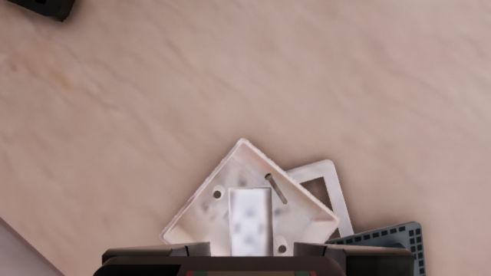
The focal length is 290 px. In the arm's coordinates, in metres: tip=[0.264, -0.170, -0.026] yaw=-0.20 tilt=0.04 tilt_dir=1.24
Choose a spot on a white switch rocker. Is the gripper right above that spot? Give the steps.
White switch rocker: at (249, 242)
Where the gripper would land: (250, 223)
Gap right in the image ~ 0.000 m
Gap up in the image ~ -0.013 m
Image right, in the arm's axes = (cos(yaw), sin(yaw)) = (cos(-0.20), sin(-0.20)) = (0.980, -0.199)
Image up, in the arm's axes = (-sin(yaw), cos(yaw)) = (0.199, 0.980)
Move = gap right * image right + gap up * image up = 0.000 * (0.980, -0.199) + (-0.013) * (0.199, 0.980) = (-0.003, -0.013) m
Goal = tip + move = (0.264, -0.170) + (-0.003, -0.013) = (0.261, -0.183) m
Distance to move = sqrt((-0.003)**2 + (-0.013)**2) = 0.013 m
Lined up (within 0.02 m)? 0.013 < 0.02, so yes
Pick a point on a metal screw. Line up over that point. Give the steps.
Metal screw: at (278, 192)
Where the gripper would land: (250, 223)
Gap right in the image ~ 0.022 m
Gap up in the image ~ 0.025 m
Image right, in the arm's axes = (cos(yaw), sin(yaw)) = (cos(-0.20), sin(-0.20)) = (0.980, -0.199)
Image up, in the arm's axes = (-sin(yaw), cos(yaw)) = (0.199, 0.980)
Move = gap right * image right + gap up * image up = 0.022 * (0.980, -0.199) + 0.025 * (0.199, 0.980) = (0.027, 0.020) m
Goal = tip + move = (0.264, -0.170) + (0.027, 0.020) = (0.291, -0.150) m
Distance to move = sqrt(0.027**2 + 0.020**2) = 0.034 m
Lined up already (within 0.02 m)? 0.034 >= 0.02, so no
